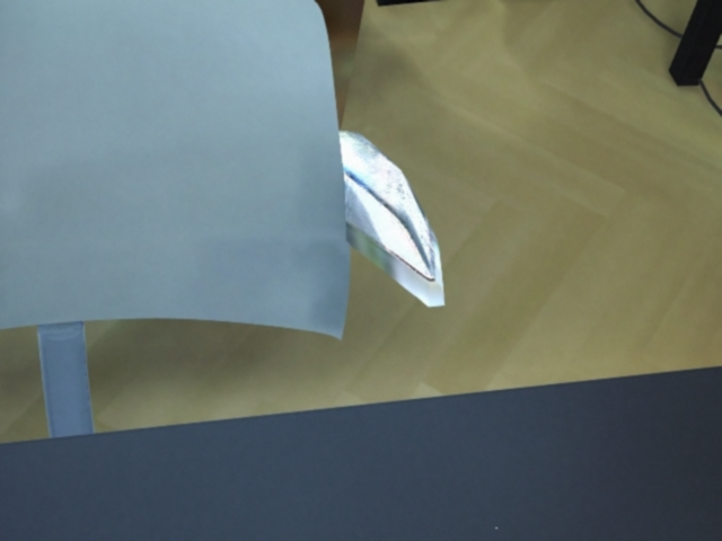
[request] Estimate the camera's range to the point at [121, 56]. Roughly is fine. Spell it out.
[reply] one hundred nine centimetres
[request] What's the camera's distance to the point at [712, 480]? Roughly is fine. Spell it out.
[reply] ninety-two centimetres
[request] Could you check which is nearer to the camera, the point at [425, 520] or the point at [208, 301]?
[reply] the point at [425, 520]
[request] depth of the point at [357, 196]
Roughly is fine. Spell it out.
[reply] one hundred fourteen centimetres
